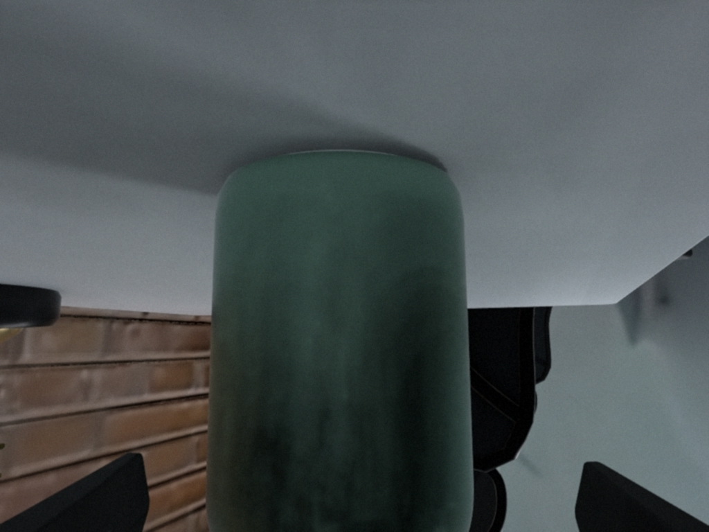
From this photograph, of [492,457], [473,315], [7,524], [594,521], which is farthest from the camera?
[473,315]

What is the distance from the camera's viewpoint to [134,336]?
0.74 meters

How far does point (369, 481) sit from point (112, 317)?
2.269ft

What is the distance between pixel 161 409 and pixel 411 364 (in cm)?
76.1

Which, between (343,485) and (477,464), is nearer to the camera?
(343,485)

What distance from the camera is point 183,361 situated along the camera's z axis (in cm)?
83.4

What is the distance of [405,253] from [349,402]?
33mm

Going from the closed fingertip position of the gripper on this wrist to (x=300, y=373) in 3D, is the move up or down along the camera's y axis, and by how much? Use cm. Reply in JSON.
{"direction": "up", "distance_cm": 2.3}

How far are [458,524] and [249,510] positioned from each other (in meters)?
0.04

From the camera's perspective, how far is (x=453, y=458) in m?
0.12

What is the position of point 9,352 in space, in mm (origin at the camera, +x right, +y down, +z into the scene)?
(-374, 93, 574)

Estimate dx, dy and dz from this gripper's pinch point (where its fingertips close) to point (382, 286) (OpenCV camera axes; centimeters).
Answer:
(0.4, -4.0, 0.1)

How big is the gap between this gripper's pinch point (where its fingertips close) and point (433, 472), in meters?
0.01

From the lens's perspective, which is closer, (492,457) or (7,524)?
(7,524)

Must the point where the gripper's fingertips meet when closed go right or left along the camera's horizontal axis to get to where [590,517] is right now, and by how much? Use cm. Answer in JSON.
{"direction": "right", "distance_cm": 4.4}

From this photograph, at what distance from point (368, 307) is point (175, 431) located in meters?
0.79

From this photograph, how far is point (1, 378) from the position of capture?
56.5 cm

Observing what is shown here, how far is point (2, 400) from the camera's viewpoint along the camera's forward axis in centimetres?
56.5

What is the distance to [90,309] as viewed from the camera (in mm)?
677

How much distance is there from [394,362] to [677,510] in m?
0.05

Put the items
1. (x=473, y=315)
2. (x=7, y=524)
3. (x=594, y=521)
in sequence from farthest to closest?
(x=473, y=315) > (x=594, y=521) > (x=7, y=524)

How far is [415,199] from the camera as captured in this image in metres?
0.12

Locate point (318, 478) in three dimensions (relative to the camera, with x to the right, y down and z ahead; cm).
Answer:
(-0.7, 4.1, 10.3)

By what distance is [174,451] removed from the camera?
80.5 cm

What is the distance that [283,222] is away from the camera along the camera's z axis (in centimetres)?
11.2

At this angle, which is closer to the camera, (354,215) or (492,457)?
(354,215)

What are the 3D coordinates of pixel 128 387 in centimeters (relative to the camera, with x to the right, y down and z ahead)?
(-31.0, 16.6, 72.7)
